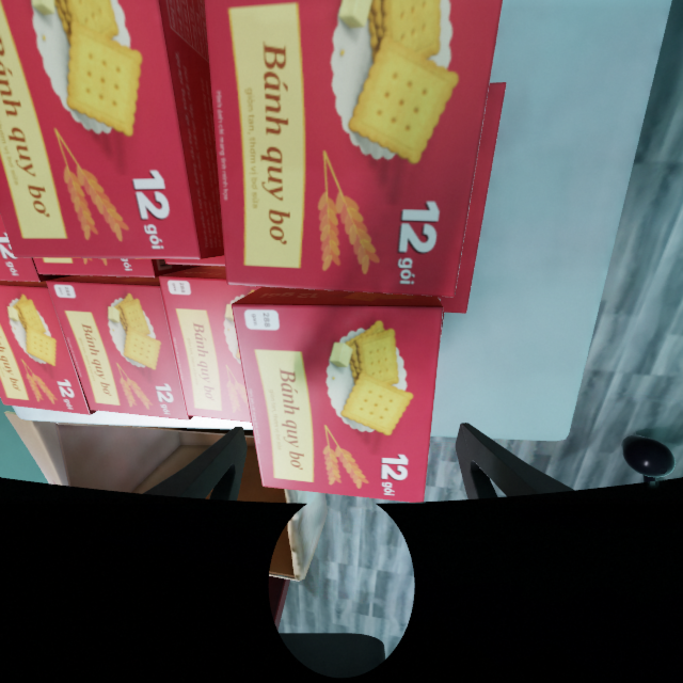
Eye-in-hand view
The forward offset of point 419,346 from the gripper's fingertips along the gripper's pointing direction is 1.8 centimeters.
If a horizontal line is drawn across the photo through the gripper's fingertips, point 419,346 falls above it.
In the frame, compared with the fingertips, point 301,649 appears lower.
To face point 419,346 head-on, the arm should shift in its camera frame up.
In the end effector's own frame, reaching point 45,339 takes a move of 23.6 centimeters left, 1.8 centimeters down and 11.7 centimeters forward.
